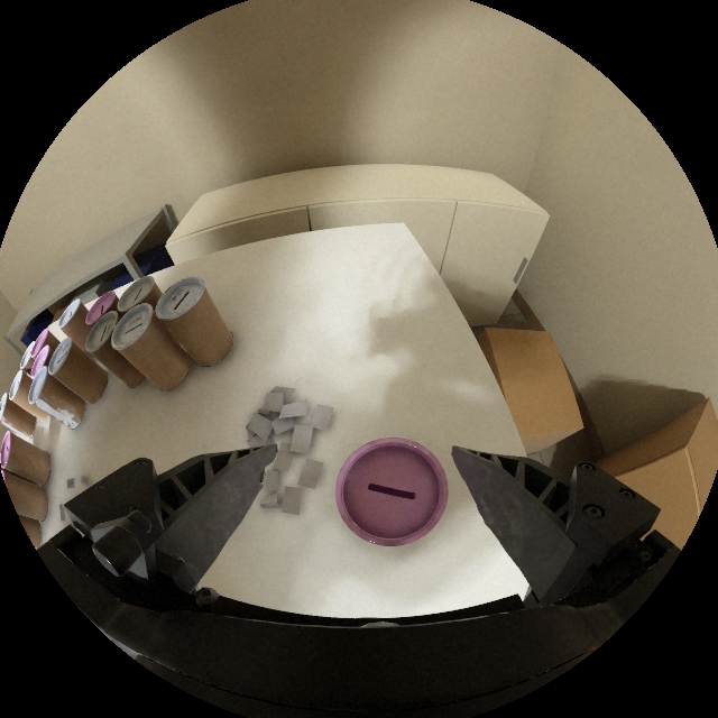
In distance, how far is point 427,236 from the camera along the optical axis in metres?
0.78

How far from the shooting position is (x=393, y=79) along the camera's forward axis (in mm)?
584

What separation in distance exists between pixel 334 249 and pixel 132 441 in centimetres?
47.6

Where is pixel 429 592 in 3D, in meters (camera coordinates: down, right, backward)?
(0.233, 0.070, -0.176)

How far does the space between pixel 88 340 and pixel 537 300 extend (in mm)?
1810

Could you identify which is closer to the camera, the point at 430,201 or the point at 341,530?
the point at 341,530

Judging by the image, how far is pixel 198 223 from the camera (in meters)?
0.64

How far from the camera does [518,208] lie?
0.71 metres

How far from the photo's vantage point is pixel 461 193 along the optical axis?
0.72m

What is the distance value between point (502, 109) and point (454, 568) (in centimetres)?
158.2

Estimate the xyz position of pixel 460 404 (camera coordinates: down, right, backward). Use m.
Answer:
(0.055, 0.122, -0.292)

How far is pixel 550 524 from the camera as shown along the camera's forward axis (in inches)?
1.65

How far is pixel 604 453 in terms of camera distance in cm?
81.9

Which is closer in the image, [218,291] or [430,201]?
[218,291]

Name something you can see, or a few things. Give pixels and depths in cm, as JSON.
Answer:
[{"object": "white lid tube", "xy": [84, 369], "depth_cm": 24.8}, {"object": "lidded tube", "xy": [159, 369], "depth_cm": 26.5}]

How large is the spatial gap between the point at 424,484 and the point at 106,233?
166.7cm

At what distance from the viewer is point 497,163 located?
3.069ft

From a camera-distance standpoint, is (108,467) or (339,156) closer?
(108,467)
